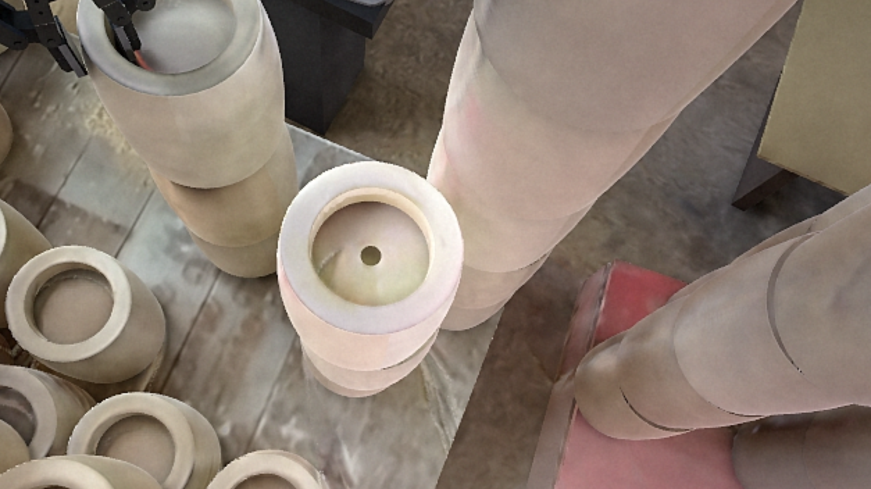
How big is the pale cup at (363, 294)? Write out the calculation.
True size ≈ 15.9 cm
Opposite edges: (351, 369), (385, 162)
Apparent size = √((385 − 351)² + (369 − 162)²) = 210 px
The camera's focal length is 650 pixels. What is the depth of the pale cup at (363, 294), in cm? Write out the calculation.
Distance from the camera = focal length × true size ÷ apparent size = 650 × 15.9 ÷ 210 = 49.2 cm
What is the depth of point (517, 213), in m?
0.443
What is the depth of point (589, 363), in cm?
79.2
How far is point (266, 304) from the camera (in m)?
0.829
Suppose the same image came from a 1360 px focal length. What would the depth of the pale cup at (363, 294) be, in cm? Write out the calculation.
Distance from the camera = focal length × true size ÷ apparent size = 1360 × 15.9 ÷ 210 = 103.0 cm
